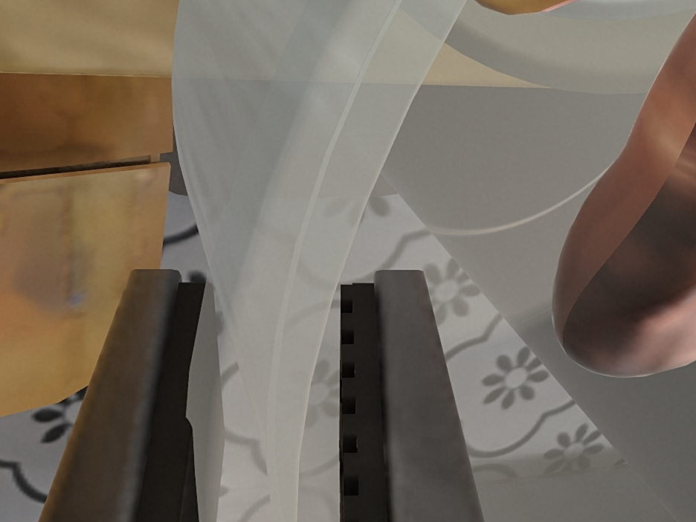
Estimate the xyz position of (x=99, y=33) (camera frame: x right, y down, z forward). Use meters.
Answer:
(-0.062, -0.057, 0.271)

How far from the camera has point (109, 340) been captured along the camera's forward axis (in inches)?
3.53

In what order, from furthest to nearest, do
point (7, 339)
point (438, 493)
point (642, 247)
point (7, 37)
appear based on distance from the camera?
point (7, 339) → point (7, 37) → point (642, 247) → point (438, 493)

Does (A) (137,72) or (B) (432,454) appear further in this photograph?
(A) (137,72)

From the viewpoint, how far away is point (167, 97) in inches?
17.22

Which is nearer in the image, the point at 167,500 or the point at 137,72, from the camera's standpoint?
the point at 167,500

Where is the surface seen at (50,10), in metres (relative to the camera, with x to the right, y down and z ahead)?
(-0.072, -0.060, 0.264)

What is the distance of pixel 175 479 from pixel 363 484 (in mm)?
14

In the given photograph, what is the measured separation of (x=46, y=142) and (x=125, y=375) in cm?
36.1

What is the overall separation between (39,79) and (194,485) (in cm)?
35.6

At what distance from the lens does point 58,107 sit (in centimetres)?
42.2

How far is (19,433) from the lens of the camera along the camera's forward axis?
1.257m

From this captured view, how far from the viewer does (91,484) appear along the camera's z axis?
0.076 meters

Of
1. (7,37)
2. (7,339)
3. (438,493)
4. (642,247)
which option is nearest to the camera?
(438,493)

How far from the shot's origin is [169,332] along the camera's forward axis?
0.302 feet

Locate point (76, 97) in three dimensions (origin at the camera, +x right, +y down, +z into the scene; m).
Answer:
(-0.105, -0.063, 0.423)

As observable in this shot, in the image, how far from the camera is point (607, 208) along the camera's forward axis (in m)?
0.191

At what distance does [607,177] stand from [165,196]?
1.047 ft

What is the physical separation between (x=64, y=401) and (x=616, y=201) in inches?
45.08

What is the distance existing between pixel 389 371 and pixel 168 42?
0.209 m

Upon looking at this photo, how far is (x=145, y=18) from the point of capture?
0.274 m

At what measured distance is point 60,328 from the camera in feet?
1.695

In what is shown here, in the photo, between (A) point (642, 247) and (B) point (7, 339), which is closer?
(A) point (642, 247)
